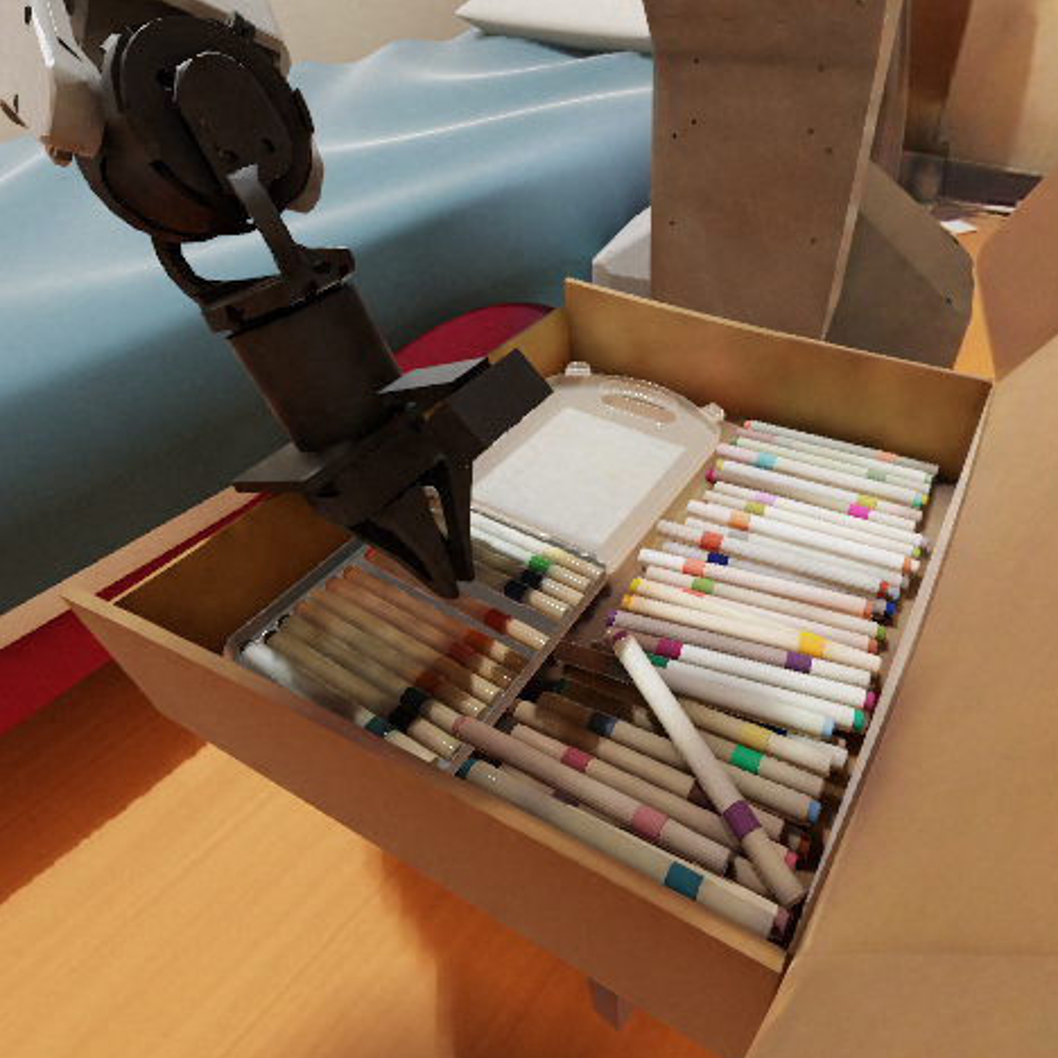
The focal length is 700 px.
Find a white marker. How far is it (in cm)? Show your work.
Pixel: (860, 557)
Edges: (687, 506), (910, 567)
Size in the image = √((910 − 687)² + (567 − 506)²) = 231 px
Physical size ≈ 12.6 cm
Distance from the camera = focal length × physical size ÷ size in the image = 700 × 12.6 ÷ 231 = 38.2 cm
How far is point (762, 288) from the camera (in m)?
0.691
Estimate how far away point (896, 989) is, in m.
0.142
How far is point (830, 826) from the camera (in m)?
0.294
